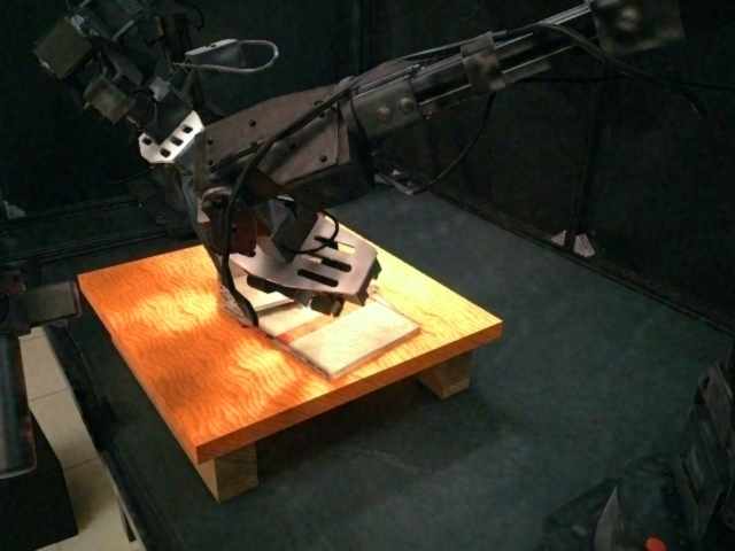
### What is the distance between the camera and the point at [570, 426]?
About 0.702 metres.

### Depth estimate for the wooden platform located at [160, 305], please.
That's 0.729 metres.

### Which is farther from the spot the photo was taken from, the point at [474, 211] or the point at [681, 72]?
I'd go with the point at [474, 211].

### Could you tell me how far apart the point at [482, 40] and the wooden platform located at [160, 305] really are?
I get 0.504 metres.

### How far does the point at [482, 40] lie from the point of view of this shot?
That's 0.347 metres.

